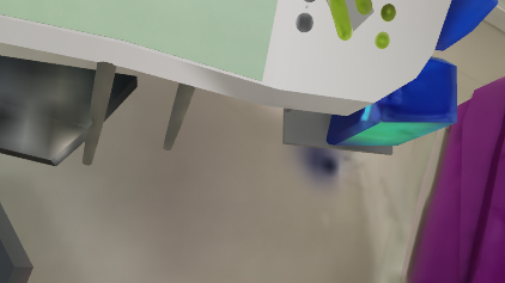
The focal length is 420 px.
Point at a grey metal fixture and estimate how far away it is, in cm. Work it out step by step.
Position in the image: (53, 93)
Edge pixels: (27, 159), (36, 61)
Apparent size = √((36 - 27)² + (159 - 61)²) = 98 px
Physical size ≈ 7.3 cm
Distance from the camera = focal length · physical size / apparent size = 420 · 7.3 / 98 = 31.3 cm
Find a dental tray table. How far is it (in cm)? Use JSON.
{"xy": [366, 50], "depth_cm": 30.3}
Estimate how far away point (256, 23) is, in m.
0.276
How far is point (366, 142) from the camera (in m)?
0.511
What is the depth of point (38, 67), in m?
0.310
